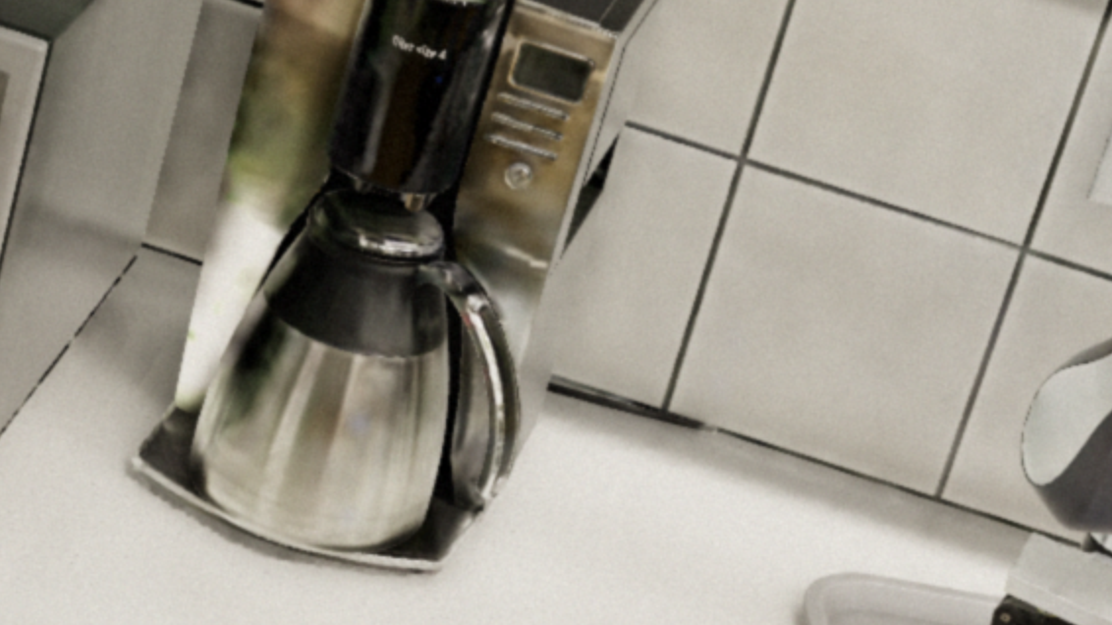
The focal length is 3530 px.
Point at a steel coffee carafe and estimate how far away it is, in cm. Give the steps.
Position in the image: (278, 415)
Opposite edges: (222, 354), (520, 432)
Size in pixels = sqrt((520 - 222)^2 + (432 - 354)^2) = 308 px
True size: about 19.3 cm
Distance from the camera = focal length * true size / size in pixels = 3530 * 19.3 / 308 = 221.2 cm
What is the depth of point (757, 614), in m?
2.274
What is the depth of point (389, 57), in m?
2.089
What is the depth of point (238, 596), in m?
2.116
